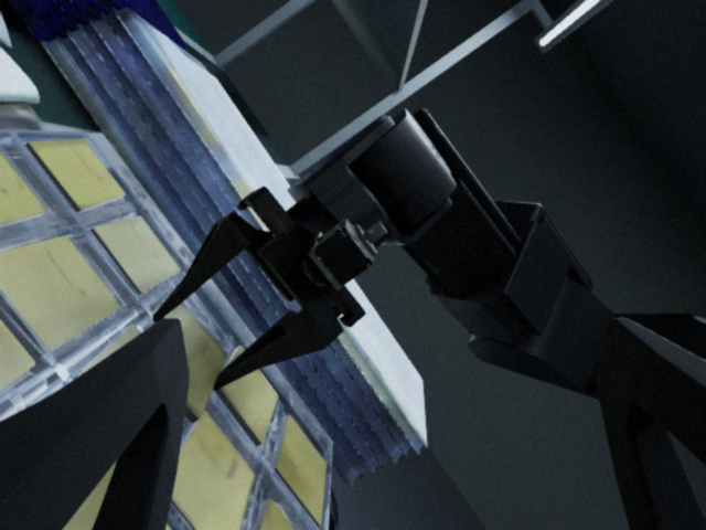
| the spot at pixel [367, 396] depth (cm) | 82.1 |
| the spot at pixel [202, 500] camera range (cm) | 37.1 |
| the spot at pixel [289, 474] observed depth (cm) | 50.7 |
| camera range to the spot at pixel [430, 244] (cm) | 55.8 |
| distance the spot at pixel [289, 474] to the spot at pixel [367, 396] (cm) | 32.0 |
| sensor-to-spot at pixel [245, 129] distance (cm) | 103.9 |
